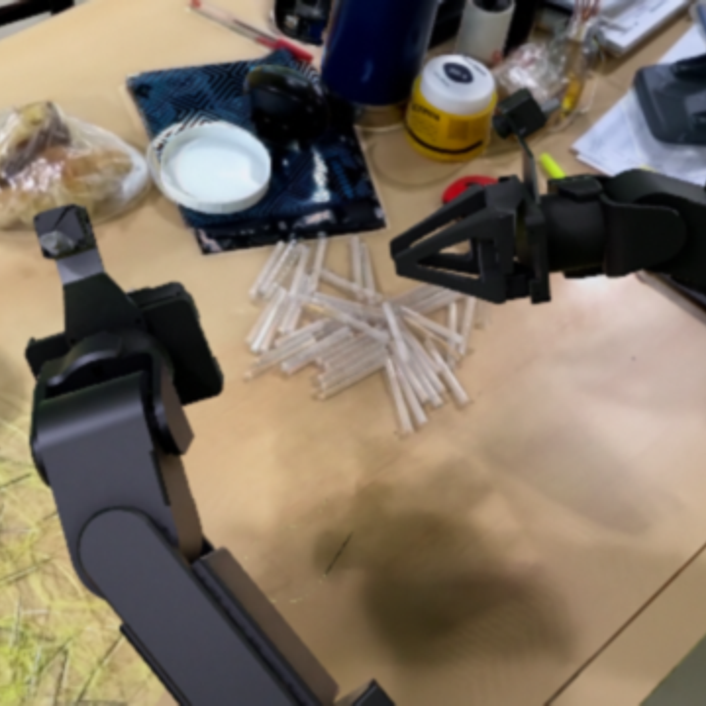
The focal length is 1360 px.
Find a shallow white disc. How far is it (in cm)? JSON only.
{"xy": [224, 171], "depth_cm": 123.4}
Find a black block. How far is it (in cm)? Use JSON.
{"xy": [689, 120], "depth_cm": 132.3}
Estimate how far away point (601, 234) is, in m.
0.946
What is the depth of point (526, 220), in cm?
91.6
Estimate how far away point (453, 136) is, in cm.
128.1
